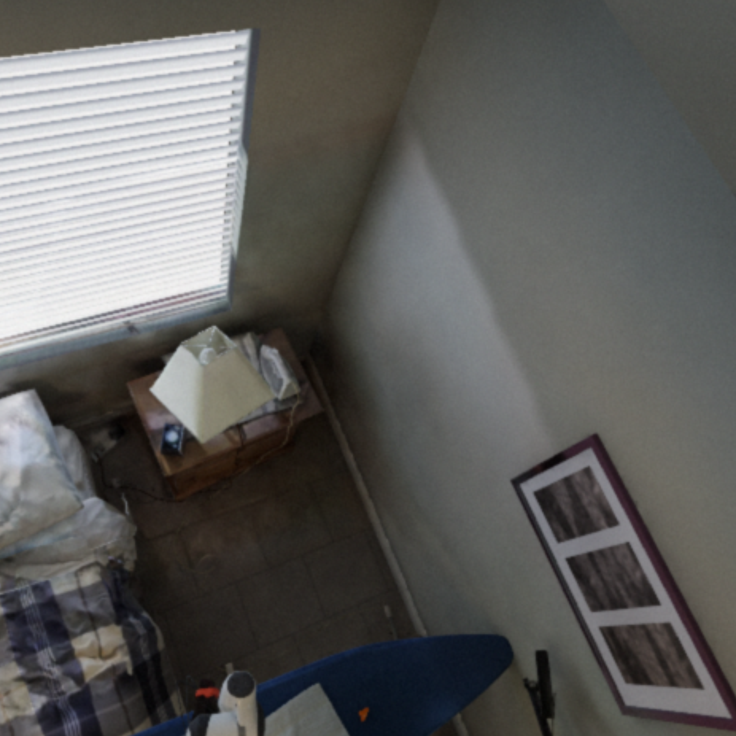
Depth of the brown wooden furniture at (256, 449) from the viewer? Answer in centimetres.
291cm.

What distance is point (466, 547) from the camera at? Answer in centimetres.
232cm.

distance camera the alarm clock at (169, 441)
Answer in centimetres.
239cm.

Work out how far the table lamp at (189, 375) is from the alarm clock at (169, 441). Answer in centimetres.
42cm.

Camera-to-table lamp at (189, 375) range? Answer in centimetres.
208cm.

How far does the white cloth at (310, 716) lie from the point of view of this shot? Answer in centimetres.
200cm.

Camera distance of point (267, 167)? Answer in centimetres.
188cm.

